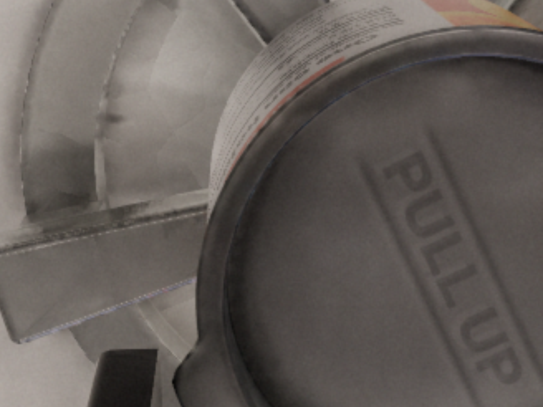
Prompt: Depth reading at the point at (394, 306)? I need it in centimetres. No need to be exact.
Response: 16

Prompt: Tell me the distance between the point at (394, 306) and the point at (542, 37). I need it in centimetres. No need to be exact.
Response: 4

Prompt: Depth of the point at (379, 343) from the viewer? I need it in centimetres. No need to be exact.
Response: 16

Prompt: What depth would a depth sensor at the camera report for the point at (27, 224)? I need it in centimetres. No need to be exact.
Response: 21

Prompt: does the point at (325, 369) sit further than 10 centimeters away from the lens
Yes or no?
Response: Yes.

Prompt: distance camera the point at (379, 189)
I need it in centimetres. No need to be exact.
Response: 16

